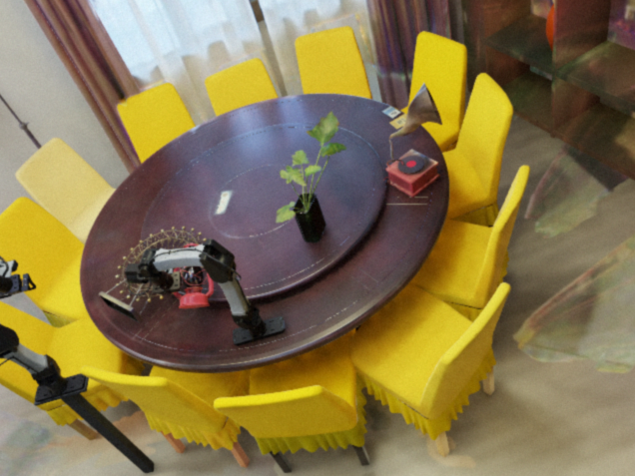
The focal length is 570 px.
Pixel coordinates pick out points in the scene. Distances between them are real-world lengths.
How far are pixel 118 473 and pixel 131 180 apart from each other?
1.486 meters

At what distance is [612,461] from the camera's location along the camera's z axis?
2269 mm

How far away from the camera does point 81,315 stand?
286.9 cm

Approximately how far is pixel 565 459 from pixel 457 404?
1.683ft

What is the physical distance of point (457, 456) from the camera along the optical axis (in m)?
2.426

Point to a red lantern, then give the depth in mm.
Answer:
[193, 291], 2120 mm

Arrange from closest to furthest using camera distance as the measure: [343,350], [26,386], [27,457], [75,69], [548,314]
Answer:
[343,350] → [26,386] → [548,314] → [27,457] → [75,69]

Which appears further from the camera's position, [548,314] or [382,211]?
[548,314]

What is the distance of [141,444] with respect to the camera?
2.841m

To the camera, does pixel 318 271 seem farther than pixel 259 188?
No

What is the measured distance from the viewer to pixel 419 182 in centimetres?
243.5

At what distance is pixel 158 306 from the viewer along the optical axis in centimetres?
238.6

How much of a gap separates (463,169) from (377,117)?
20.09 inches

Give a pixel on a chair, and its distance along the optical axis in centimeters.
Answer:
(422, 331), 230.5 centimeters

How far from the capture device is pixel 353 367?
7.609 ft

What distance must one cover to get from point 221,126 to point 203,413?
1.675m

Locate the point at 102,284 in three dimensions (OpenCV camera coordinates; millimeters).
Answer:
(-969, 211, 2568)

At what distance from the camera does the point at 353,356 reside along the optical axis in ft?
7.665

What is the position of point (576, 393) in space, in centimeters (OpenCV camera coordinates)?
(110.9, 66.6, 248.2)
